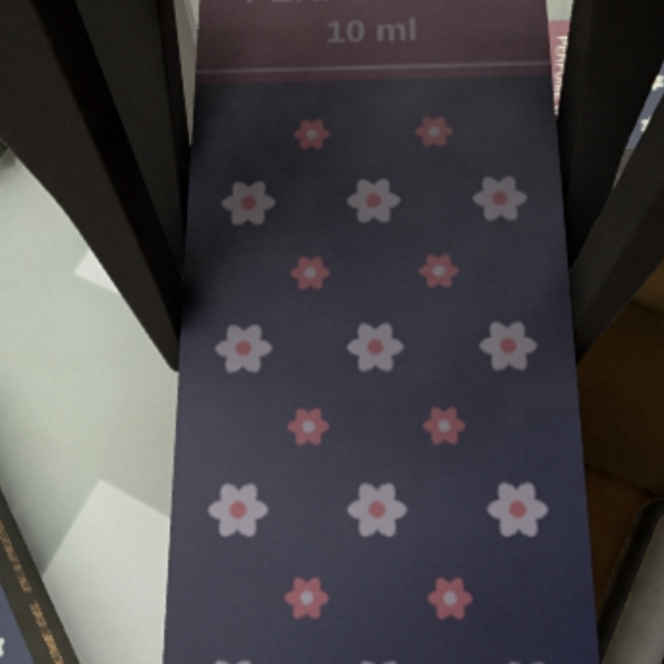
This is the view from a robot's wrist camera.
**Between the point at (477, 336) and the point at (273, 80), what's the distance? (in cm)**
5.6 centimeters

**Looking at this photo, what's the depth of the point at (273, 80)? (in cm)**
10.5 centimeters

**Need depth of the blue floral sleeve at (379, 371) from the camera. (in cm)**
8.6 centimeters

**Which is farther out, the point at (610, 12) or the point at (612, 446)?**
the point at (612, 446)

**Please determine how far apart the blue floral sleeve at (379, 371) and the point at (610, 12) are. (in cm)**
6.4 centimeters

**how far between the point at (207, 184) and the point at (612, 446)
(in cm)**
77.7 centimeters

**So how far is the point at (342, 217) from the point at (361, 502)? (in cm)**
4.5 centimeters

